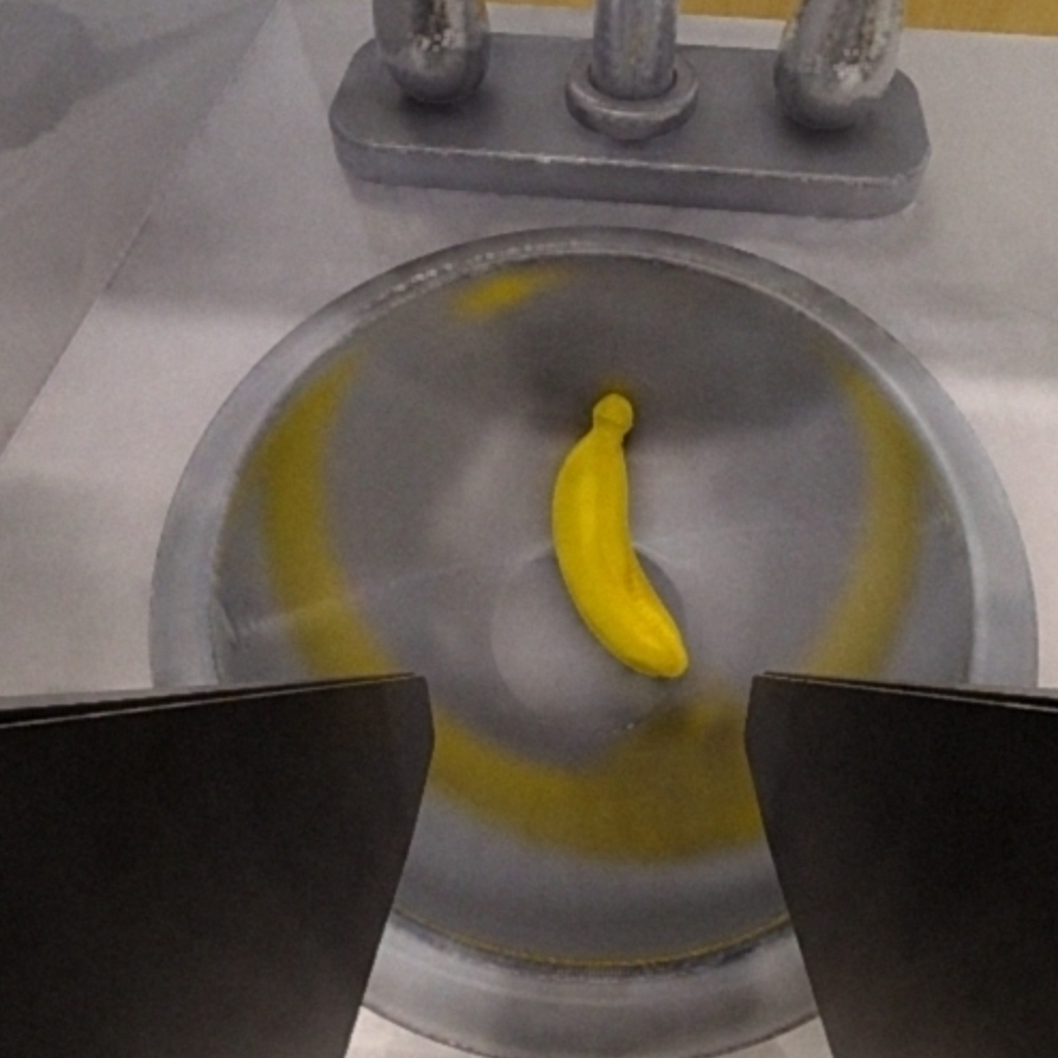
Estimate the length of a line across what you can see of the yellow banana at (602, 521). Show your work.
True span ~ 5.9 cm
Endpoints: (584, 438), (636, 669)
Apparent span = sqrt((636 - 584)**2 + (669 - 438)**2) = 237 px
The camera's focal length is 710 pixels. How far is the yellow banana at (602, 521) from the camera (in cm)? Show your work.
Distance = focal length * true span / apparent span = 710 * 5.9 / 237 = 17.7 cm
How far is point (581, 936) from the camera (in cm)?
11.1
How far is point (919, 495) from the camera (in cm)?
14.5
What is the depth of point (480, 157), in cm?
17.2
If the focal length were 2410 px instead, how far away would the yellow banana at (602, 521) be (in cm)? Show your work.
Distance = focal length * true span / apparent span = 2410 * 5.9 / 237 = 60.0 cm
